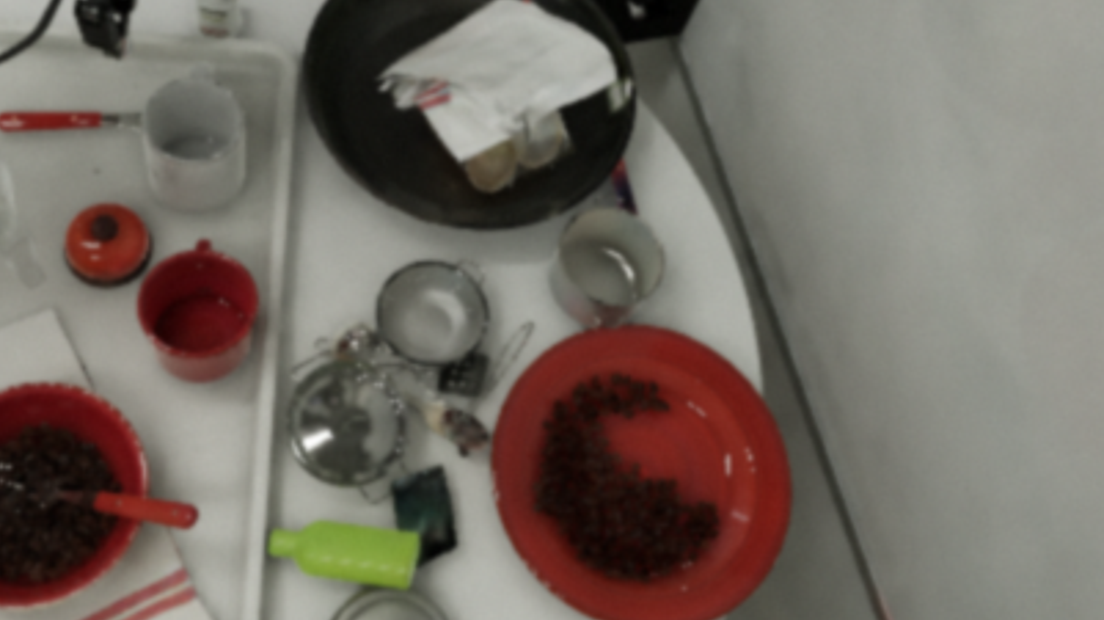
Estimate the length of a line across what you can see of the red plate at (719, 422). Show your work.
True span ~ 25.6 cm
Edge pixels: (512, 543), (770, 414)
Span in the image = sqrt((770 - 512)**2 + (543 - 414)**2) = 288 px
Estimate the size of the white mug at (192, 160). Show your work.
True span ~ 12.9 cm
Edge pixels: (192, 64), (192, 214)
Span in the image = 214 - 64 = 150 px
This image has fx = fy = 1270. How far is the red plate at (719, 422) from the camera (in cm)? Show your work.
Depth = focal length * true span / span in the image = 1270 * 25.6 / 288 = 112.9 cm
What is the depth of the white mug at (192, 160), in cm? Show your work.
Depth = focal length * true span / span in the image = 1270 * 12.9 / 150 = 109.2 cm
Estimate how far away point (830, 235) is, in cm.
123.8
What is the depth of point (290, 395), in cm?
105.8
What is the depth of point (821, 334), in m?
1.282
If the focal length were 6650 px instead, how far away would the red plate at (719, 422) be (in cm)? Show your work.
Depth = focal length * true span / span in the image = 6650 * 25.6 / 288 = 591.1 cm
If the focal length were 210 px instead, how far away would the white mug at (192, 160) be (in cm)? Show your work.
Depth = focal length * true span / span in the image = 210 * 12.9 / 150 = 18.1 cm
